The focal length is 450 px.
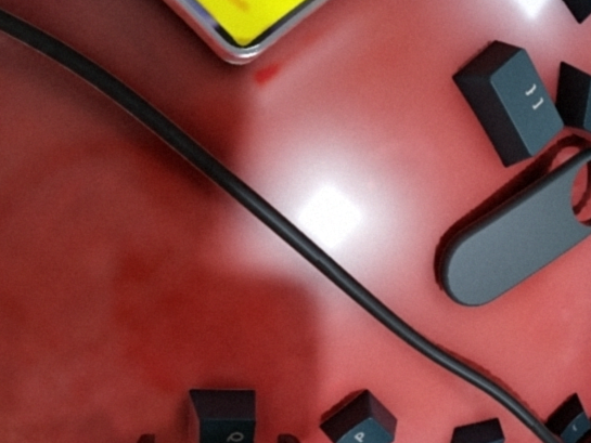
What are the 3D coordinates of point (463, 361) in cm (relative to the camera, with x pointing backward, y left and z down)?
(-12.3, -5.2, 3.9)

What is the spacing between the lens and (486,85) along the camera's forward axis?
0.095 meters

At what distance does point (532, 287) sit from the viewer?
0.122 metres

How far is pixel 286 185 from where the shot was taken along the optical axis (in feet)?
0.332

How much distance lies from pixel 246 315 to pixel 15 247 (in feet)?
0.196

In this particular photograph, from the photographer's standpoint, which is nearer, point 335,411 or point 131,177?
point 131,177

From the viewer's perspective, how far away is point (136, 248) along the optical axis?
0.098 metres

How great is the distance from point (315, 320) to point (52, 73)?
86mm

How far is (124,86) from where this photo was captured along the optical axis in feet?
0.267

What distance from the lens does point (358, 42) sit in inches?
3.79

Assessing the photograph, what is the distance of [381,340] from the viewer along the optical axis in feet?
0.380

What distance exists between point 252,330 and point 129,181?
4.7cm

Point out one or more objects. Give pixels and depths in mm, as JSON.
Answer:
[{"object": "black keycap", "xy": [358, 417], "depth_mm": 112}, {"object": "dark grey keycap puller", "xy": [476, 249], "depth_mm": 107}, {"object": "black keyboard cable", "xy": [413, 338], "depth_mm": 112}]

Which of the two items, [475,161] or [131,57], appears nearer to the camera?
[131,57]

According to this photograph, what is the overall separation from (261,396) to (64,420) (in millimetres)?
58

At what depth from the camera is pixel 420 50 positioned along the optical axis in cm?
9.9

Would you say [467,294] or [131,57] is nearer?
[131,57]

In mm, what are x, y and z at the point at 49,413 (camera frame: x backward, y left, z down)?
(-104, 69, 54)
